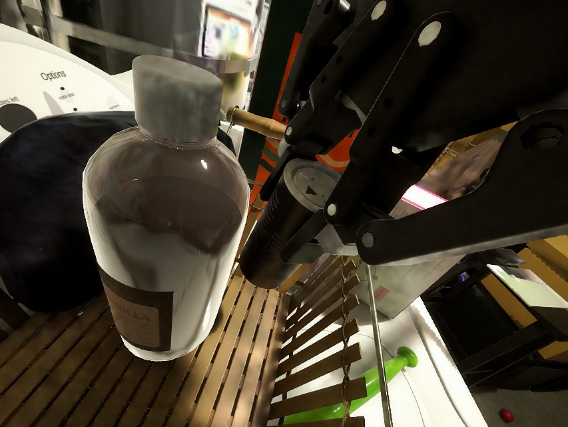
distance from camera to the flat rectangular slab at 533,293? 91.7 centimeters.
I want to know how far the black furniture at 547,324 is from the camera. 81.0 centimeters.
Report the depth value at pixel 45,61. 23.3 centimeters.
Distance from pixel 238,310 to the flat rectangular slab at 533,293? 128.7 centimeters.
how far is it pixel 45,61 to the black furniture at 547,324 142.9 centimeters.
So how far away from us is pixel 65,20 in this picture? 55.9 centimeters.
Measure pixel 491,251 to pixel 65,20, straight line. 172.8 centimeters.
